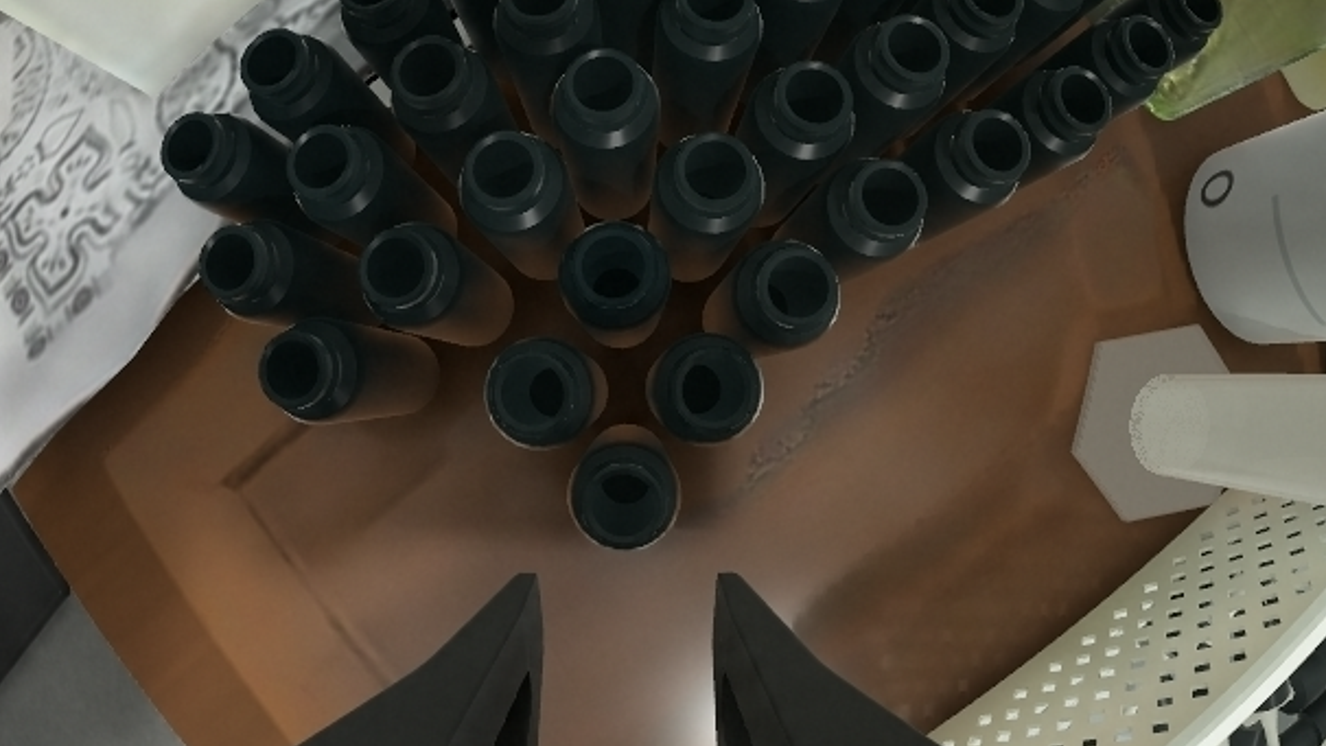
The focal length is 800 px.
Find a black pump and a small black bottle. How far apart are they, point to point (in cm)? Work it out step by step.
Black pump: at (1303, 733), depth ≈ 16.2 cm
Small black bottle: at (622, 469), depth ≈ 11.9 cm
Difference in the image plane ≈ 21.6 cm
Depth difference = 16.2 − 11.9 = 4.3 cm
Straight-line distance = √(difference in the image plane² + depth difference²) = √(21.6² + 4.3²) = 22.0 cm
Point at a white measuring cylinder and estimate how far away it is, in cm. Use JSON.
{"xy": [1191, 445], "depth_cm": 15.2}
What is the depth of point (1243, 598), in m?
0.14
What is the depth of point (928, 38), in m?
0.12
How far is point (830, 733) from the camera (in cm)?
6.4
